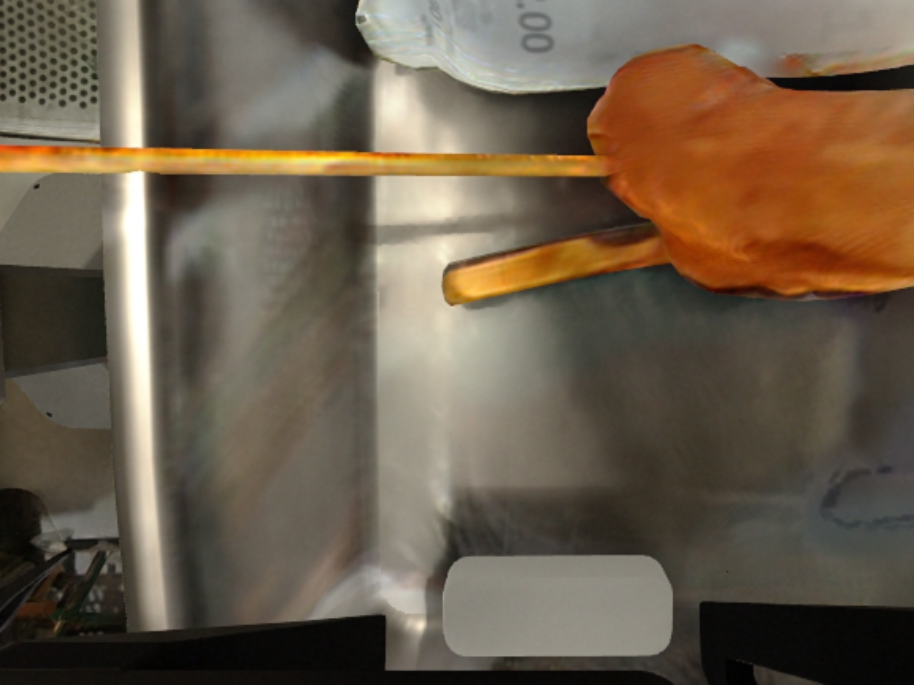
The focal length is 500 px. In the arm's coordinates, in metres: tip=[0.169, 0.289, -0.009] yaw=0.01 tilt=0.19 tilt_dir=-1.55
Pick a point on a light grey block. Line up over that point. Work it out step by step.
Light grey block: pixel (519, 601)
Going straight down, the gripper lands at: (541, 616)
Error right in the image ≈ -0.005 m
Error up in the image ≈ 0.003 m
Image right, in the arm's axes = (cos(yaw), sin(yaw)) = (cos(0.01), sin(0.01)) = (1.000, 0.010)
Image up, in the arm's axes = (-sin(yaw), cos(yaw)) = (-0.010, 1.000)
Move = error right * image right + error up * image up = -0.005 * (1.000, 0.010) + 0.003 * (-0.010, 1.000) = (-0.005, 0.003) m
New position = tip + move = (0.169, 0.289) + (-0.005, 0.003) = (0.164, 0.292) m
Length of the move = sqrt((-0.005)^2 + 0.003^2) = 0.006 m
Lined up before moving (within 0.02 m)? 0.006 < 0.02, so yes
